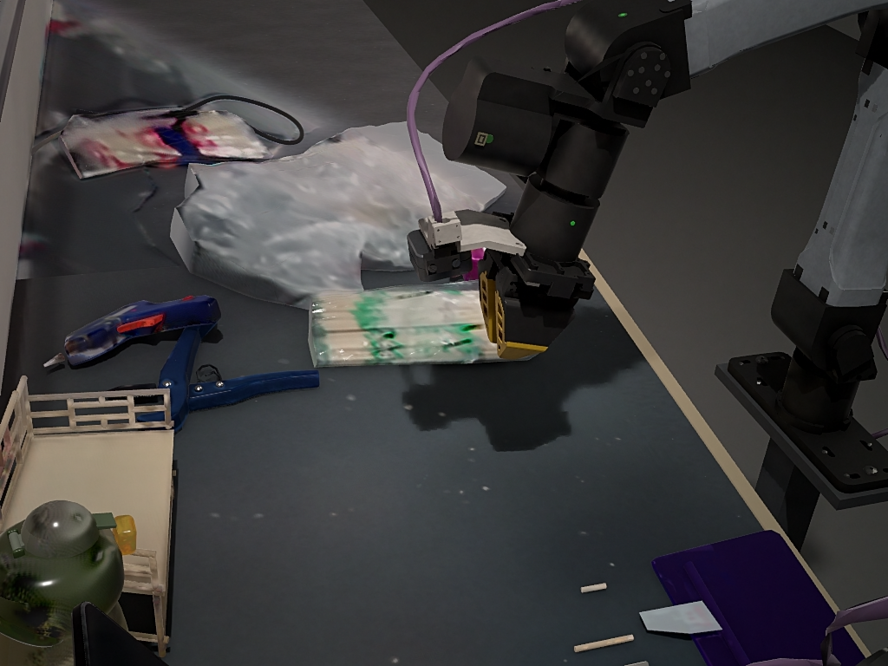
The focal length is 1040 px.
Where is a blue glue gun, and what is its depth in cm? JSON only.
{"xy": [101, 331], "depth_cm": 99.1}
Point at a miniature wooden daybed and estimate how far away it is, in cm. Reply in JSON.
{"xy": [112, 484], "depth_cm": 76.2}
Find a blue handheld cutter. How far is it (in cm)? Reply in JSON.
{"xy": [185, 357], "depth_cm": 98.8}
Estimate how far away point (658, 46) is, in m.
0.683
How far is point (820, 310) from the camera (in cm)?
86.8
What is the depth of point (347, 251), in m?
1.147
